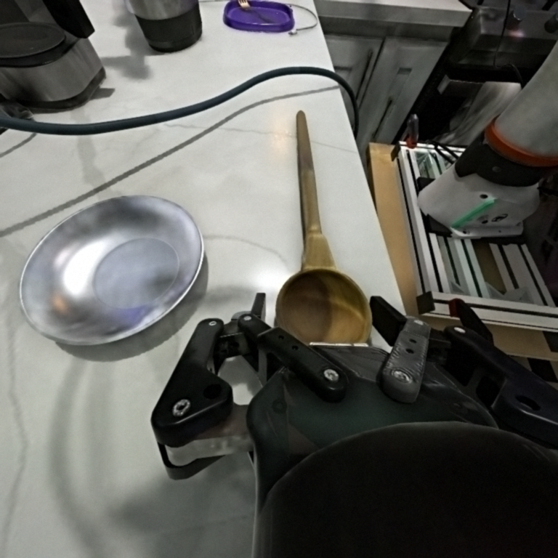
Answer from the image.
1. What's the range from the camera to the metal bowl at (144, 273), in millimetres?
approx. 176 mm
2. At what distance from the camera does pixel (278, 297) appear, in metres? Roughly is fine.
approx. 0.15 m
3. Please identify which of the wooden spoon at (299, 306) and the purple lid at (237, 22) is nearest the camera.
the wooden spoon
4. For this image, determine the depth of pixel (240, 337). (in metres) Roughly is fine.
approx. 0.10 m
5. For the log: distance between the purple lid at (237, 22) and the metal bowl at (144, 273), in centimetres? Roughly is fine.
approx. 62 cm
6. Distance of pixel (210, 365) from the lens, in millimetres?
approx. 82 mm
